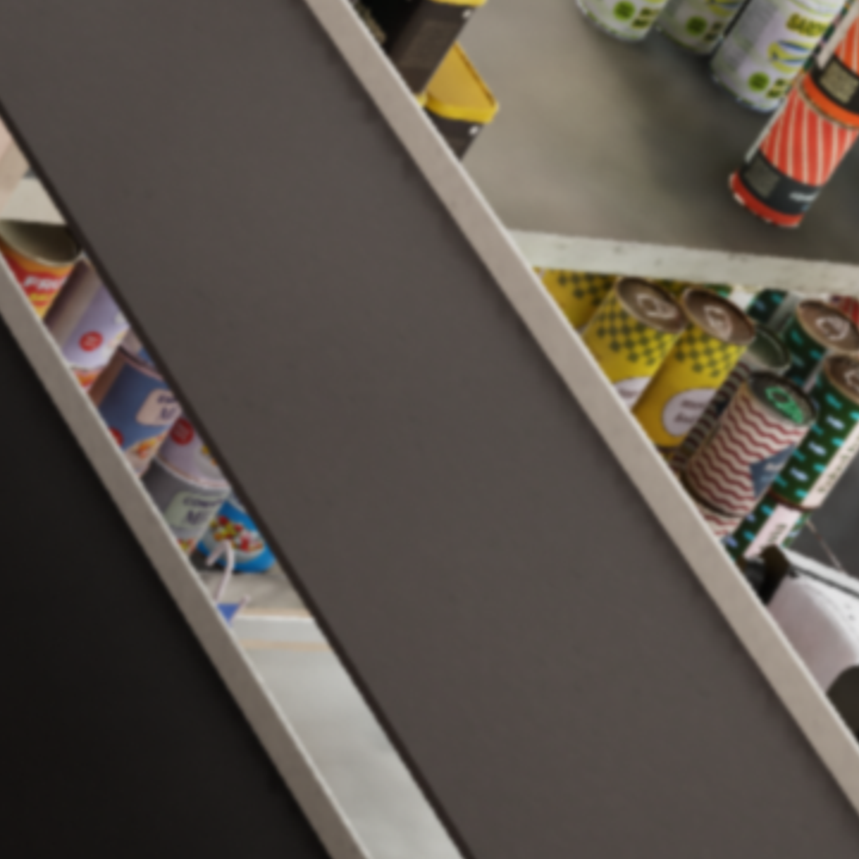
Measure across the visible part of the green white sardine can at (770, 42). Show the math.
Real size ≈ 5.2 cm
Edge pixels: (737, 20), (803, 64)
Size in the image = sqrt((803 - 737)^2 + (64 - 20)^2) = 79 px
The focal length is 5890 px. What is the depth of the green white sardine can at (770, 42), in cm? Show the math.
Depth = focal length * real size / size in the image = 5890 * 5.2 / 79 = 387.7 cm
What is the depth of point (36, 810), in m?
2.921
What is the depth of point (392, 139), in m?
3.018
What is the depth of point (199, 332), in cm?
277.1
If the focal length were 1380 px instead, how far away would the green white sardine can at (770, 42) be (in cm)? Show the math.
Depth = focal length * real size / size in the image = 1380 * 5.2 / 79 = 90.8 cm
